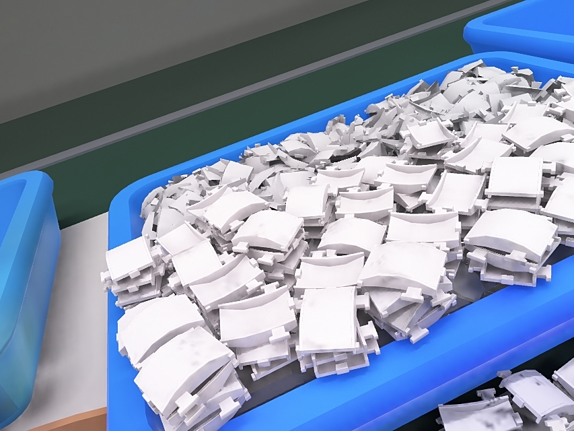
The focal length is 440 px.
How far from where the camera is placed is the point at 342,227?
222 mm

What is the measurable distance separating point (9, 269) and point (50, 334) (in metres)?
0.08

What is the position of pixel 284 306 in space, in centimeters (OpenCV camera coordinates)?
(-0.1, 3.7, 18.1)

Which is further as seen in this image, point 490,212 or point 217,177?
point 217,177

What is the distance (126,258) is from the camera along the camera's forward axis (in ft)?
0.72

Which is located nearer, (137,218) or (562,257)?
(562,257)

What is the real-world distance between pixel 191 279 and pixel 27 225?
21.0 cm

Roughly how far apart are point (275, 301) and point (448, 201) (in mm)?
99

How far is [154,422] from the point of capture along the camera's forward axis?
0.588ft

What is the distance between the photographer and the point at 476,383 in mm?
215

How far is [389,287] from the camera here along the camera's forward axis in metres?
0.17

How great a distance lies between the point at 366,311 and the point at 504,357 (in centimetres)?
7.3

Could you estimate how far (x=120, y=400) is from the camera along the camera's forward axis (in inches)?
7.43

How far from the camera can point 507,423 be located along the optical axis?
0.610 ft

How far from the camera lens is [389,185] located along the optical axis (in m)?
0.25

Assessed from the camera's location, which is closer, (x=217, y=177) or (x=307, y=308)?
(x=307, y=308)

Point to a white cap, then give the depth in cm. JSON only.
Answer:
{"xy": [460, 185], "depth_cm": 22.0}

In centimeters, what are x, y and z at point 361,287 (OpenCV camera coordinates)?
(3.1, 3.0, 18.7)
